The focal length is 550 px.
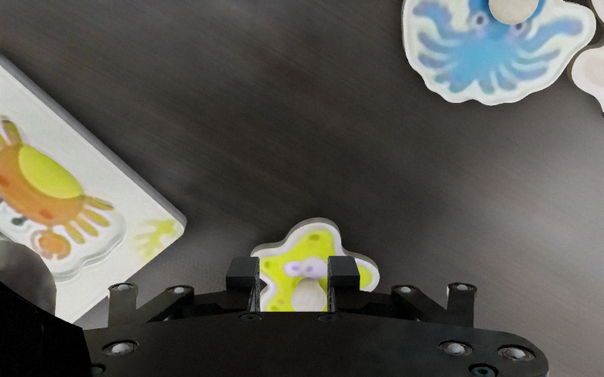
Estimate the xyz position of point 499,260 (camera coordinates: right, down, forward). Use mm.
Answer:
(73, 27, 206)

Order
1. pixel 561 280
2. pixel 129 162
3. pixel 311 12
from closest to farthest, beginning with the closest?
pixel 311 12 < pixel 129 162 < pixel 561 280

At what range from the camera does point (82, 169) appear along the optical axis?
17.9 centimetres

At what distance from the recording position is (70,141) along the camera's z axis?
0.573ft

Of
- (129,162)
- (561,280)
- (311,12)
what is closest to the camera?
(311,12)

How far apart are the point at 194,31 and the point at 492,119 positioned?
0.098m

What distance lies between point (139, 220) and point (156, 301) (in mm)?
65

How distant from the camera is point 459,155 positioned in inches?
7.26

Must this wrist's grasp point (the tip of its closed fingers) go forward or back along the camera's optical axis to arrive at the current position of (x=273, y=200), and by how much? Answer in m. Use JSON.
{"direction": "forward", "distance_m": 0.027}

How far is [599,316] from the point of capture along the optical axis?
0.220 metres

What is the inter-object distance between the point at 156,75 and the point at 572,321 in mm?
184

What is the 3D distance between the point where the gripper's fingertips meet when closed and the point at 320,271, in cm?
3.9

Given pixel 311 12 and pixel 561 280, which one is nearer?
pixel 311 12

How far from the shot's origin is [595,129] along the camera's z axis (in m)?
0.180

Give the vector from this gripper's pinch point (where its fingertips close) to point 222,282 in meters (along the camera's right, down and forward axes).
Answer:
(-0.028, 0.006, 0.045)

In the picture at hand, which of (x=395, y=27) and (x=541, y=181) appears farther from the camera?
(x=541, y=181)

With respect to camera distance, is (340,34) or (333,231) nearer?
(340,34)

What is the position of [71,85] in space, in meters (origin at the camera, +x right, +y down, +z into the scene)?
(-0.072, -0.032, 0.172)

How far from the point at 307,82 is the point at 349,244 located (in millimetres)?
64

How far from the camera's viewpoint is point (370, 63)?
169mm

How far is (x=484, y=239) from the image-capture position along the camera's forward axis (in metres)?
0.201

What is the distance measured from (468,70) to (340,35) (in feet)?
0.131

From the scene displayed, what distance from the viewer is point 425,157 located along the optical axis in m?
0.185

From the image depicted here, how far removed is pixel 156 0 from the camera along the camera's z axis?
0.160 metres

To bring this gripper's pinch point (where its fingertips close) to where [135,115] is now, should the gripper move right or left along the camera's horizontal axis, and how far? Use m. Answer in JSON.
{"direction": "left", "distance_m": 0.051}

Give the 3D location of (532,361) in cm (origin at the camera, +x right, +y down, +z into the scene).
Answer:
(3.9, 2.9, 9.4)

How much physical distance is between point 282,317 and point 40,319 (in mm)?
98
